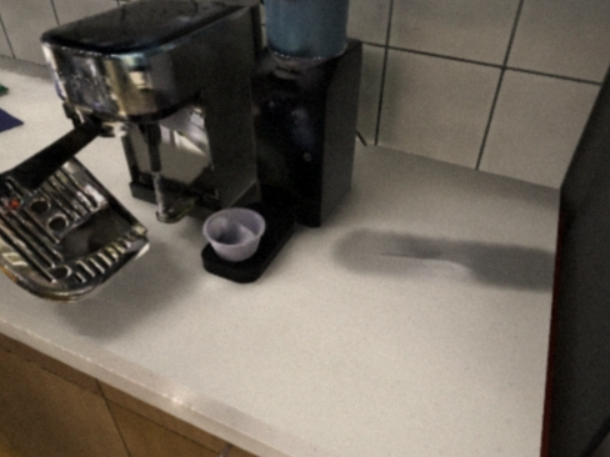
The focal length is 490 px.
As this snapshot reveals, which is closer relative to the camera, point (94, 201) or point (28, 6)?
point (94, 201)

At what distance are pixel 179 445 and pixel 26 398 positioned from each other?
390 mm

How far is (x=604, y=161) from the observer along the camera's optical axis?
76.9 centimetres

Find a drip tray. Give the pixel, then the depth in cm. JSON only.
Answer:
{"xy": [34, 234], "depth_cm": 57.4}

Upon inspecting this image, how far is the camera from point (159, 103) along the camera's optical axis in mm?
578

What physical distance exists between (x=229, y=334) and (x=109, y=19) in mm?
424

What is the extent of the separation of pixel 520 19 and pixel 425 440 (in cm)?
62.5

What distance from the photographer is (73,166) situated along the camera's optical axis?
63.3 cm

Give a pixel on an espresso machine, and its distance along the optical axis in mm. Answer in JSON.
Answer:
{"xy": [158, 65], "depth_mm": 556}

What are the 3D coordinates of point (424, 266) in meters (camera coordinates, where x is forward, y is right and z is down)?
(0.708, 0.176, 0.056)

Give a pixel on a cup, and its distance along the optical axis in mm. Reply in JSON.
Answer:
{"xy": [246, 227], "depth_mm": 714}

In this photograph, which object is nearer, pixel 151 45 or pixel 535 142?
pixel 151 45

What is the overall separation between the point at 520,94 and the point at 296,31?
422 mm

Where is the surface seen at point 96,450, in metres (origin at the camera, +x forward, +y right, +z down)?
(0.941, -0.390, 0.416)

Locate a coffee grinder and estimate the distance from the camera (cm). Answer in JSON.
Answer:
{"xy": [304, 110], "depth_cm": 64.6}

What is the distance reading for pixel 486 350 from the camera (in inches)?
23.42

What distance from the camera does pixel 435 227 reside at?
0.777 m

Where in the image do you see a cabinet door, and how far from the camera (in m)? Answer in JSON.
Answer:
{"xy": [80, 435], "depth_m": 0.929}

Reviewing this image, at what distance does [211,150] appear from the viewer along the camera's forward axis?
69.3cm

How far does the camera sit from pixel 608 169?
0.730 m

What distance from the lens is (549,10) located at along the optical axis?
0.708 meters

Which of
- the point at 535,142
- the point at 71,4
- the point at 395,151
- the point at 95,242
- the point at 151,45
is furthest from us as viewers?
the point at 71,4
